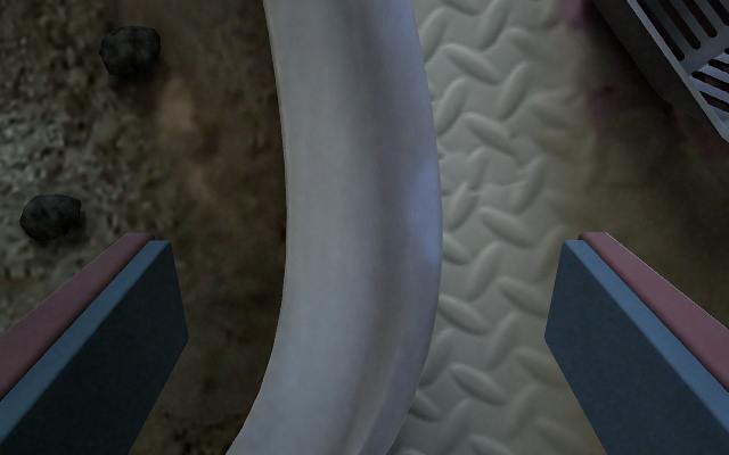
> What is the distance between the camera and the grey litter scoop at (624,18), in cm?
20.3 cm
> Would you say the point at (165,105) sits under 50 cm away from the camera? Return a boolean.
true
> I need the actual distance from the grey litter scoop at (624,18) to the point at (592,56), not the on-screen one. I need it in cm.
2.1 cm
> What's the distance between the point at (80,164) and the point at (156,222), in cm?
4.0 cm
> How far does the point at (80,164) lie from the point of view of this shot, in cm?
20.4 cm
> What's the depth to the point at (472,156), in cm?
22.0 cm
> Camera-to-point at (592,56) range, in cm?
22.0 cm
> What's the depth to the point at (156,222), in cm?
20.8 cm
